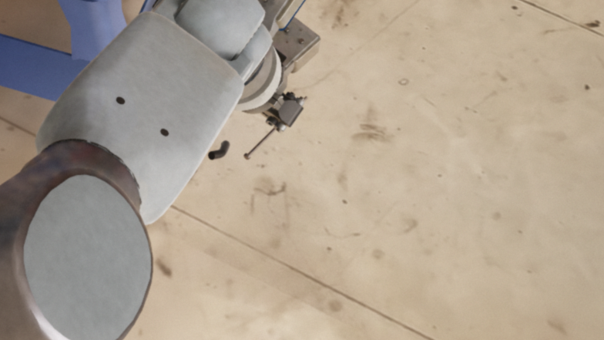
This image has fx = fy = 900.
- Which of the spot at pixel (x=96, y=220) or the spot at pixel (x=74, y=22) is the shorter distance from the camera?
- the spot at pixel (x=96, y=220)
- Which of the spot at pixel (x=11, y=257) or the spot at pixel (x=113, y=144) is the shorter distance from the camera?
- the spot at pixel (x=11, y=257)
- What's the distance to the spot at pixel (x=122, y=39) from the camera position, in cm?
- 60.7 centimetres
- how far apart the spot at pixel (x=74, y=22) and the spot at pixel (x=113, y=144)
(in cm)
- 46.9 centimetres
- What's the range from the camera to the spot at pixel (x=152, y=54), in cm?
- 60.9 centimetres
- How far from the camera would you say the spot at pixel (x=139, y=159) is, in cm?
- 53.8 centimetres
